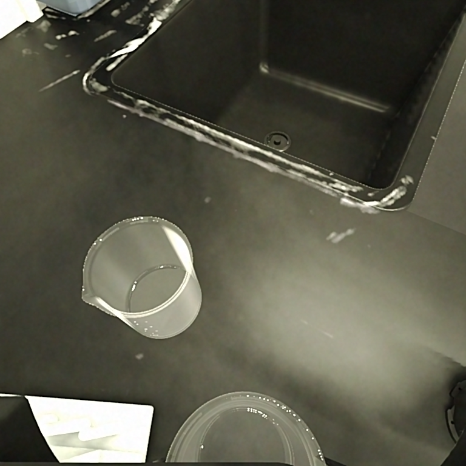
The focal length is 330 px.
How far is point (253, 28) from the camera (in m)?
0.771
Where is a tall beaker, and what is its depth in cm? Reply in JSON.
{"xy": [133, 278], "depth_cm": 31.5}
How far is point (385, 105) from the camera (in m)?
0.789
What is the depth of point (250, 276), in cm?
32.5
